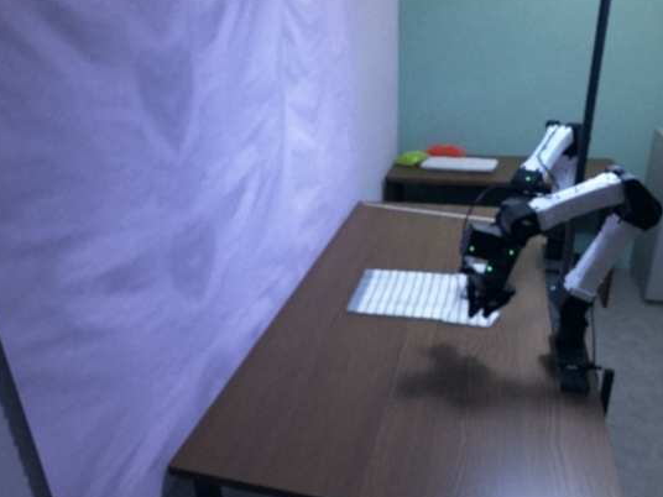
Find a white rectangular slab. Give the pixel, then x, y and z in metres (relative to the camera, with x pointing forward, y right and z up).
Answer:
[455,162], at (3.038, 0.674, 0.466)

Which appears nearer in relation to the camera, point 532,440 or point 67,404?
point 67,404

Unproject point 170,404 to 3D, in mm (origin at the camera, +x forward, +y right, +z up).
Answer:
(1094, -316, -306)

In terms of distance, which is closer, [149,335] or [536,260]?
[149,335]

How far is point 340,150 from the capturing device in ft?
7.07

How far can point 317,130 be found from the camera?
1858 mm

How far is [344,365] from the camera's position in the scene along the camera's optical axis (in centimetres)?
137.1

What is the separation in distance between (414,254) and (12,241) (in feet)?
4.67

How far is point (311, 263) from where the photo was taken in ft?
6.23

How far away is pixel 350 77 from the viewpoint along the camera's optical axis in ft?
7.28

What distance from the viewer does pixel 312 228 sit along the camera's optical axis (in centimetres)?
188.4

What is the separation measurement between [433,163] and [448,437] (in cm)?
212.9

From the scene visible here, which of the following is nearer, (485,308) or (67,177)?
(67,177)

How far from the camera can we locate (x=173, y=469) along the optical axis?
1.09 meters

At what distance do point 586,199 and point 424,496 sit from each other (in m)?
0.68

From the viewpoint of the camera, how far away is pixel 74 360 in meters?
0.83

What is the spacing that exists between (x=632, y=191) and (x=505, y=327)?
50.2 cm

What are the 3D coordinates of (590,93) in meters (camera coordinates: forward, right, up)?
(1.371, 0.633, 0.379)
